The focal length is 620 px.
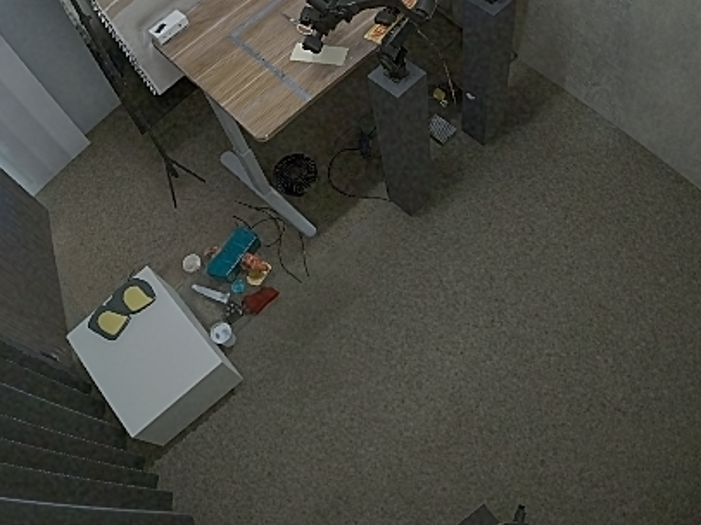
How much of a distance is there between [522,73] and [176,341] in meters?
2.09

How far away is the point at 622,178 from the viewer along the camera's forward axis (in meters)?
2.65

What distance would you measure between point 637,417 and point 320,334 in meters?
1.36

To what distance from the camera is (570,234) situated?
2584mm

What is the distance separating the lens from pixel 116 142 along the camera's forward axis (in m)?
3.13

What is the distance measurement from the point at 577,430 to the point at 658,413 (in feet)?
1.17

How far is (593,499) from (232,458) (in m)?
1.46

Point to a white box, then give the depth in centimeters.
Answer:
(166, 382), 227.1 centimeters

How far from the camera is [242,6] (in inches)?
86.44

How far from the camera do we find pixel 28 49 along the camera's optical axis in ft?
8.41

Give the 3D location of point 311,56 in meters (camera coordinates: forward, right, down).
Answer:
(2.040, -0.134, -0.711)

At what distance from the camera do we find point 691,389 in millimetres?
2248

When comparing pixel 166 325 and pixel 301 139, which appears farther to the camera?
pixel 301 139

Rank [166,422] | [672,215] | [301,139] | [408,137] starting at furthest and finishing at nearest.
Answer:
[301,139]
[672,215]
[166,422]
[408,137]

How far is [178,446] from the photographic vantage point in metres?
2.46

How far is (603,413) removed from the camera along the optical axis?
227.6cm

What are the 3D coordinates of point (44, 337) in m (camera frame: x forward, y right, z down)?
(2.464, -1.343, 0.336)

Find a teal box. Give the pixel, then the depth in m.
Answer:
(244, 240), 2.692 m

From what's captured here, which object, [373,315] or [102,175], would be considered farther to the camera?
[102,175]
